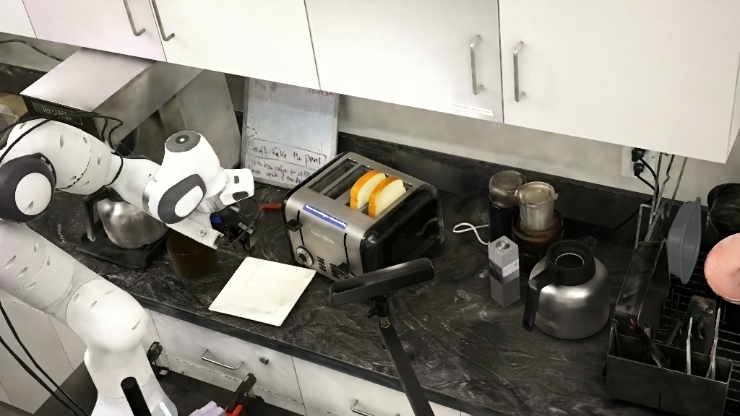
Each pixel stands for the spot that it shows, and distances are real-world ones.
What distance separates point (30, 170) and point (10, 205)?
63 mm

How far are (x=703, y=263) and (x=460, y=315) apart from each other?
1.730 feet

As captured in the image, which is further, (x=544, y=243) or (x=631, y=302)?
(x=544, y=243)

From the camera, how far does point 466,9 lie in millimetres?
1673

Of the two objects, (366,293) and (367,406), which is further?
(367,406)

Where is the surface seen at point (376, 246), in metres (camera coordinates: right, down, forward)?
(0.014, 0.081, 2.020)

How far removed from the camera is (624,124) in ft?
5.451

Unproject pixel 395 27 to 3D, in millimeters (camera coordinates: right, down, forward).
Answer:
(47, -331, 1770)

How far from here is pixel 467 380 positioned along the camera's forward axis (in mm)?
1906

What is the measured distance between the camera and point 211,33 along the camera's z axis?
79.17 inches

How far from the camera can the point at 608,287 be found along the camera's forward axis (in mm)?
1922

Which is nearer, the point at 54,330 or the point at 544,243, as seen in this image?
the point at 544,243

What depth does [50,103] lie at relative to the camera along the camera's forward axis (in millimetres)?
2090

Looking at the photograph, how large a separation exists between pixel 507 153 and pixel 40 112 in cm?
105.7

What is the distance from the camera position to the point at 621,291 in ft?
5.731

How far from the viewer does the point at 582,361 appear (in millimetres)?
1909

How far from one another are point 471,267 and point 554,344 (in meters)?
0.293
